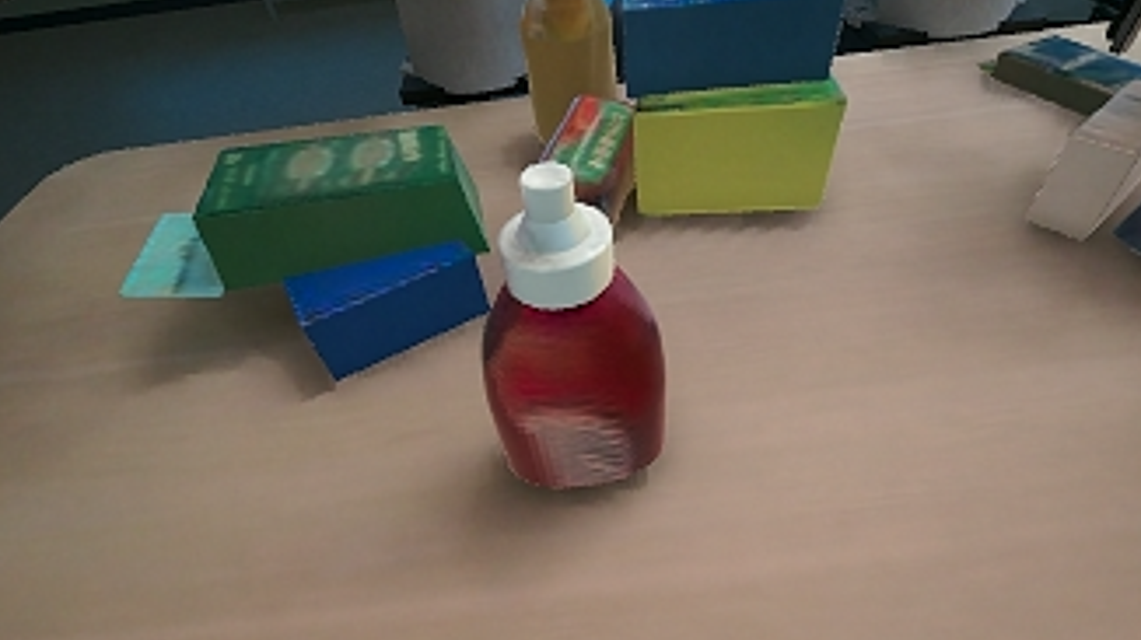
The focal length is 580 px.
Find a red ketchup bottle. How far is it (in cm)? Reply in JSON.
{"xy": [537, 365], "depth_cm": 22.0}
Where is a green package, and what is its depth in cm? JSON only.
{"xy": [250, 222], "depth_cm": 32.3}
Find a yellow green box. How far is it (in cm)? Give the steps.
Pixel: (792, 138)
Edge pixels: (633, 150), (836, 140)
Span in pixels = sqrt((836 - 633)**2 + (150 - 140)**2) = 203 px
Physical span ~ 13.5 cm
Distance from the camera = focal length * physical span / span in pixels = 580 * 13.5 / 203 = 38.6 cm
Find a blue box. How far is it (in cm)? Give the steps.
Pixel: (383, 295)
Edge pixels: (304, 333), (475, 255)
Span in pixels = sqrt((475 - 304)**2 + (333 - 255)**2) = 188 px
Physical span ~ 10.4 cm
Distance from the camera = focal length * physical span / span in pixels = 580 * 10.4 / 188 = 32.1 cm
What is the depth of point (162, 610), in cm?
26.4
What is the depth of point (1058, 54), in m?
0.502
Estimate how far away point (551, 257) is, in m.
0.192
